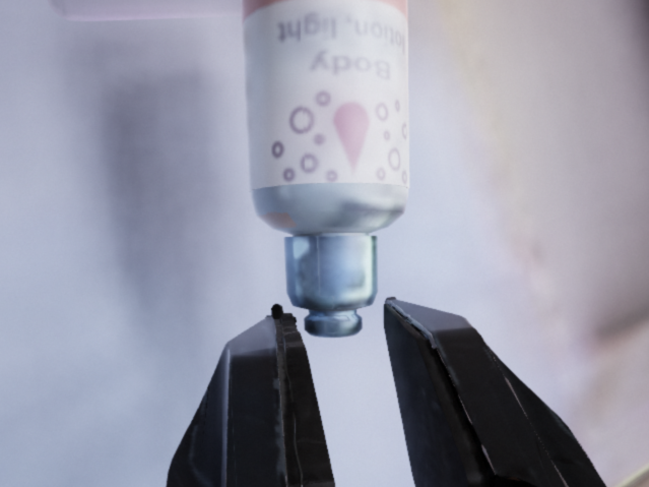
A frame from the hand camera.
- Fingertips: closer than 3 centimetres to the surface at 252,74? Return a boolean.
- False
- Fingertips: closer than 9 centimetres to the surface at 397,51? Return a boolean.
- True
